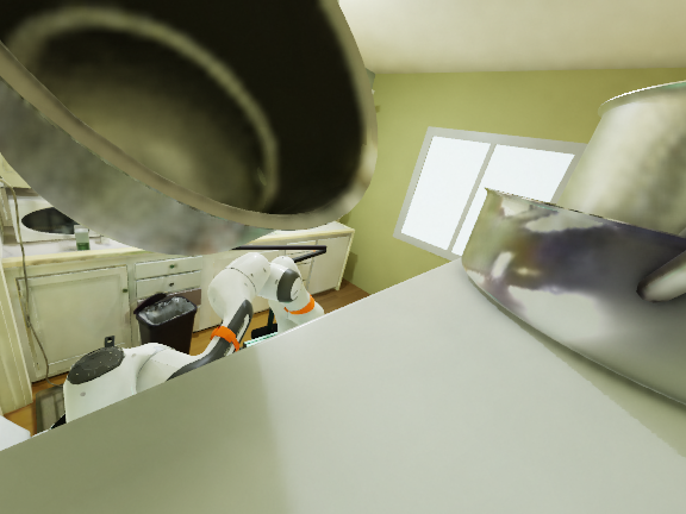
The metal container at 566,283 or the waste bin at 175,333: which one is nearer the camera?
the metal container
Find the distance between the waste bin at 175,333 and the drawer at 144,268. (Unit: m)
0.504 m
Tell me the distance between the metal container at 566,283 and pixel 316,100. (Unit: m)
0.191 m
Distance from pixel 235,114 to pixel 57,497 in m?
0.205 m
Estimate how far from the lens pixel 557,294 is. (Unit: m)
0.184 m
Depth-wise, which is further back, the drawer at 144,268 or pixel 316,100?
the drawer at 144,268
